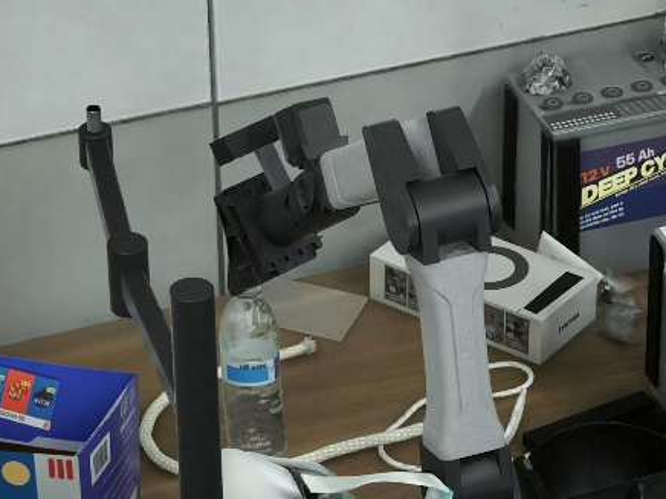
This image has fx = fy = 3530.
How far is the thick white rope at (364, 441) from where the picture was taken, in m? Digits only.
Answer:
3.7
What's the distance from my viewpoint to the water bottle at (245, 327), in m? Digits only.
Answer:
3.6
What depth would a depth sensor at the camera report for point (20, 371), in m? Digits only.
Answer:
3.5
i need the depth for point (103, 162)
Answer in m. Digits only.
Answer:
2.8
